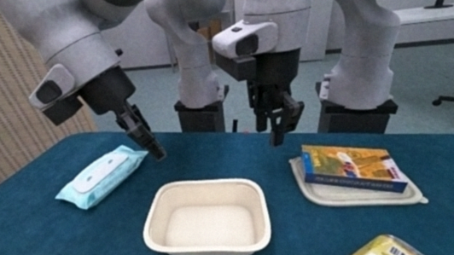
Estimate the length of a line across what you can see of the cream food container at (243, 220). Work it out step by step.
Actual size ≈ 18.7 cm
Opposite edges: (146, 219), (268, 217)
Apparent size = sqrt((268 - 146)^2 + (219 - 217)^2) = 122 px
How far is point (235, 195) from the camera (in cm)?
37.9
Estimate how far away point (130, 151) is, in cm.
55.7
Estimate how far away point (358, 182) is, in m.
0.368
